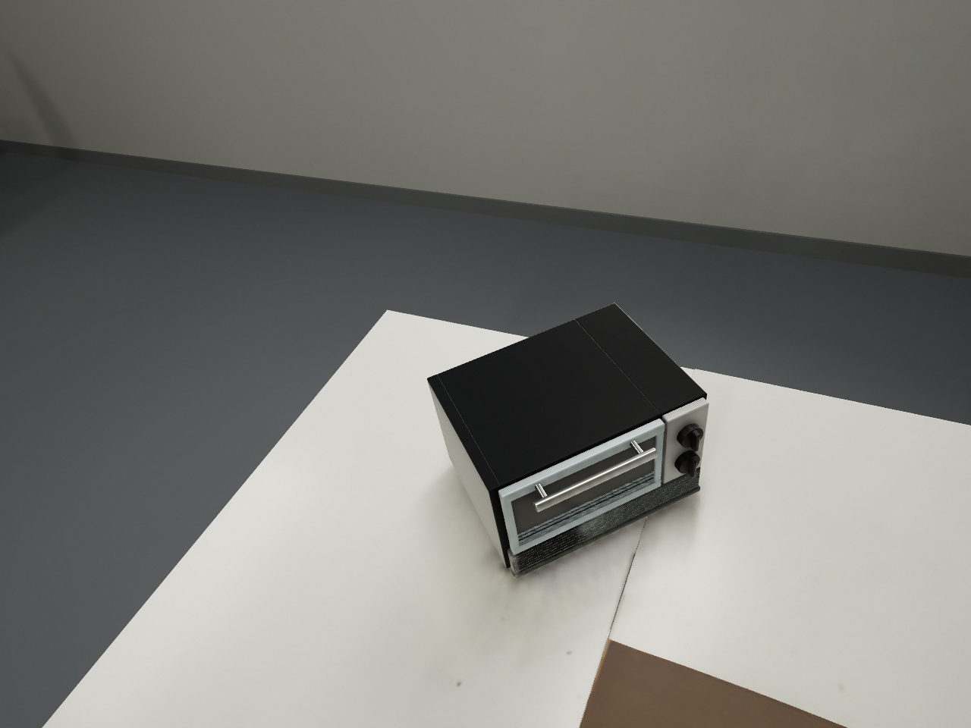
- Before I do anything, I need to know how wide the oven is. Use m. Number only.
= 0.321
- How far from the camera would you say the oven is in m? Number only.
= 0.785
